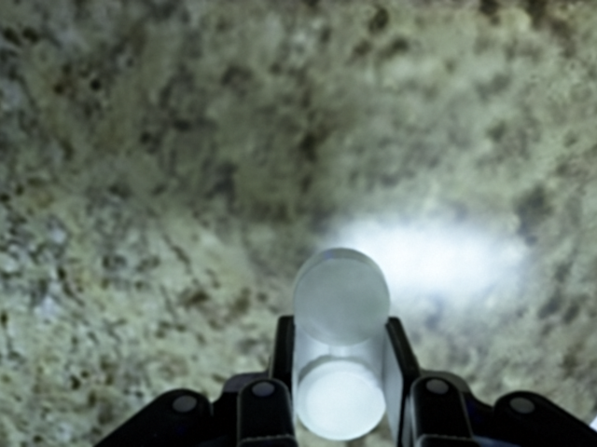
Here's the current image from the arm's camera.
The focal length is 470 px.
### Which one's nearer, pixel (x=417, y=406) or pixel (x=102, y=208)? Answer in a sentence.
Between pixel (x=417, y=406) and pixel (x=102, y=208), the one more in the foreground is pixel (x=417, y=406).

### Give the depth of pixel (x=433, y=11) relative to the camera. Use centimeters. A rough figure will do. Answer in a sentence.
By my estimate, pixel (x=433, y=11) is 19cm from the camera.

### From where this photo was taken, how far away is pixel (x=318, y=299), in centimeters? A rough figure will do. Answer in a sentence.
By my estimate, pixel (x=318, y=299) is 14cm from the camera.

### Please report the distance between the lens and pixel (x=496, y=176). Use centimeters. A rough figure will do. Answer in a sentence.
Pixel (x=496, y=176) is at a depth of 21cm.

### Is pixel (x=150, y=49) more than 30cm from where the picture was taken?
no

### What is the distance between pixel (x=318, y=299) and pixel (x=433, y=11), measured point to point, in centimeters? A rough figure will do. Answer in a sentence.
The direct distance between pixel (x=318, y=299) and pixel (x=433, y=11) works out to 13cm.

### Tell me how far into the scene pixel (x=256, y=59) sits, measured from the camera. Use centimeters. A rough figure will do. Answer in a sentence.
Pixel (x=256, y=59) is at a depth of 20cm.

